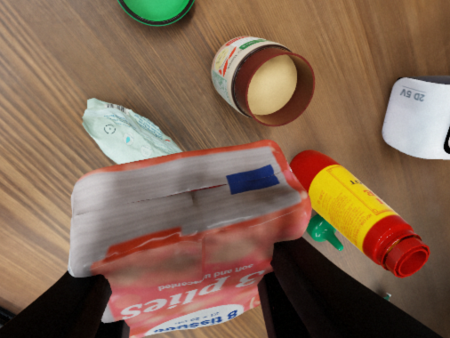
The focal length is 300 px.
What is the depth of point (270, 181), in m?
0.073
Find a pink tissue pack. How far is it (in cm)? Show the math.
Pixel: (201, 245)
Opposite edges: (68, 263), (310, 216)
Size in the image = sqrt((310 - 68)^2 + (263 - 216)^2) = 247 px
Actual size ≈ 5.3 cm
Distance from the camera = focal length * actual size / size in the image = 300 * 5.3 / 247 = 6.4 cm
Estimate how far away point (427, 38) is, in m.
0.350
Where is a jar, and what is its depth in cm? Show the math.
Pixel: (276, 90)
Opposite edges: (215, 56), (309, 103)
Size in the image = sqrt((309 - 215)^2 + (103 - 56)^2) = 105 px
Actual size ≈ 9.4 cm
Distance from the camera = focal length * actual size / size in the image = 300 * 9.4 / 105 = 26.9 cm
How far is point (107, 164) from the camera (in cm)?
30.5
